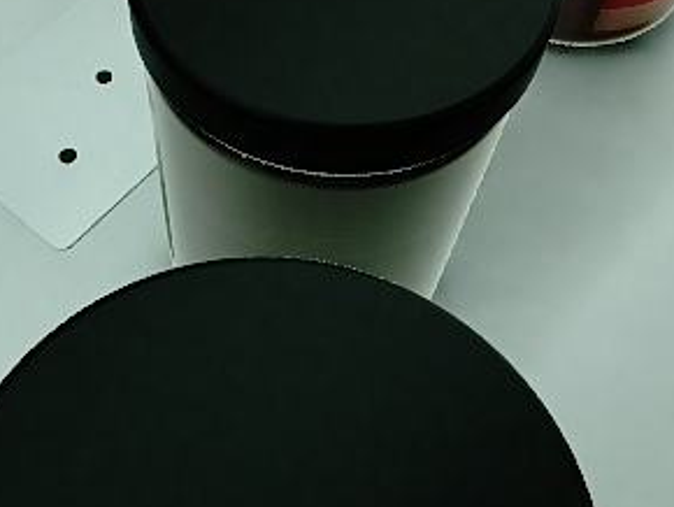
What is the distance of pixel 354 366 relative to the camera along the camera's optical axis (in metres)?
0.131

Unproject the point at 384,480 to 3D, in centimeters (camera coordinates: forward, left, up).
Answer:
(12.3, -0.6, -2.9)

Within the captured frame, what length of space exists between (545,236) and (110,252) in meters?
0.134

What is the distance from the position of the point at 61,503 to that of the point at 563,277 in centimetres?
21.1

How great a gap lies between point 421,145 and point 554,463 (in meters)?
0.071

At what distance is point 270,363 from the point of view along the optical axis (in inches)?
5.10

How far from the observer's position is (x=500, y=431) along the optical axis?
12.8 centimetres

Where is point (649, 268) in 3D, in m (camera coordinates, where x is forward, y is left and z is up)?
(0.305, -0.095, -0.005)

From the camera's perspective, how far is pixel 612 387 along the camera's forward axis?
285 mm

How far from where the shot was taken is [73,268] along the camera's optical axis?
11.28 inches

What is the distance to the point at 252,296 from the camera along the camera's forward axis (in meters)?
0.134

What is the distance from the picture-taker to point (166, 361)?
0.128m

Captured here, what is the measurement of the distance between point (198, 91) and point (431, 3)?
0.047 metres

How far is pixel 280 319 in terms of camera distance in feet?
0.436

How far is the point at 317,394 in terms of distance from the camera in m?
0.128

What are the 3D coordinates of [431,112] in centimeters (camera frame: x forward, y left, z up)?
(17.4, -1.6, 2.5)

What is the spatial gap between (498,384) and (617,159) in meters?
0.209
